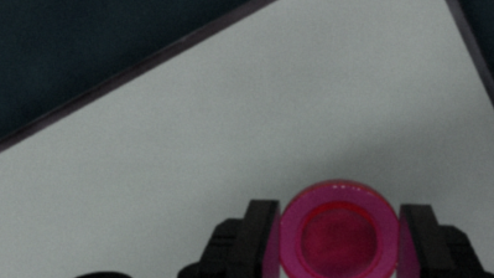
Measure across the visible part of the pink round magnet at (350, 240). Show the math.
True size ≈ 2.8 cm
Edges: (278, 240), (399, 240)
Size in pixels = 399 - 278 = 121 px
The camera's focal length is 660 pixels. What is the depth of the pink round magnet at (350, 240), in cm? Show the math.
Depth = focal length · true size / size in pixels = 660 · 2.8 / 121 = 15.3 cm
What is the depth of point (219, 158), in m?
0.19
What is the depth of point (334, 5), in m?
0.17
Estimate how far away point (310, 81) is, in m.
0.18
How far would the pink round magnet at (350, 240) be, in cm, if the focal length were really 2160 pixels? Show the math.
Depth = focal length · true size / size in pixels = 2160 · 2.8 / 121 = 50.0 cm
